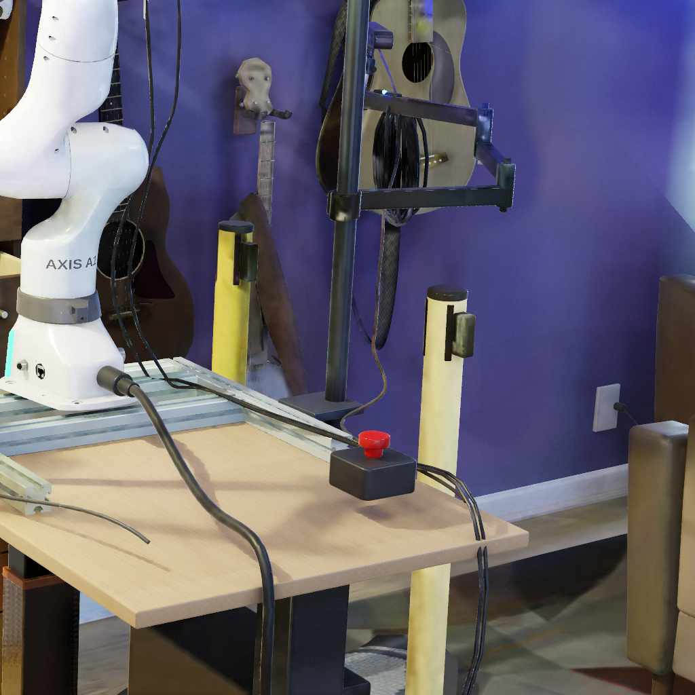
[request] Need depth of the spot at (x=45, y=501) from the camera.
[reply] Depth: 2.65 metres.
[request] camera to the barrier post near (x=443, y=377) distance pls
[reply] About 3.28 metres.
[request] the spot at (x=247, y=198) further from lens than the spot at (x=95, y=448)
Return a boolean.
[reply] true
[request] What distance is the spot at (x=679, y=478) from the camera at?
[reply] The camera is 3.91 metres from the spot at (x=679, y=478).
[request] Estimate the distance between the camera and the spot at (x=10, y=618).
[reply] Roughly 3.25 metres.
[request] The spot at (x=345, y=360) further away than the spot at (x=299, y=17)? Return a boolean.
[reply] false
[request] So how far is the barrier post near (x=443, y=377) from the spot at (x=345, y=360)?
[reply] Approximately 0.23 metres.
